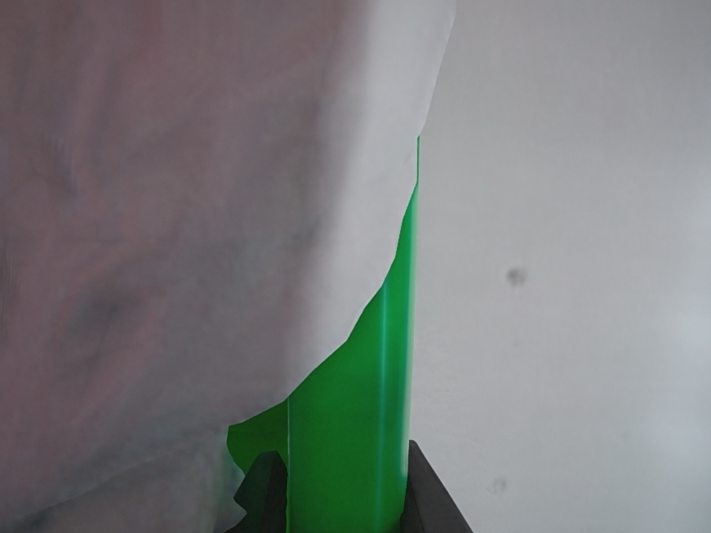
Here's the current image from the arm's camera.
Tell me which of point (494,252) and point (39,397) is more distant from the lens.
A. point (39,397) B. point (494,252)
B
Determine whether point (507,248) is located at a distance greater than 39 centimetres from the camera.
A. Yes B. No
B
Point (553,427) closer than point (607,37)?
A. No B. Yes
A
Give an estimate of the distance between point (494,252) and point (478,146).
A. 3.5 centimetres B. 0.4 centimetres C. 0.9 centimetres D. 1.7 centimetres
A
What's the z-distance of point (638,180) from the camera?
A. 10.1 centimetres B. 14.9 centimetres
B
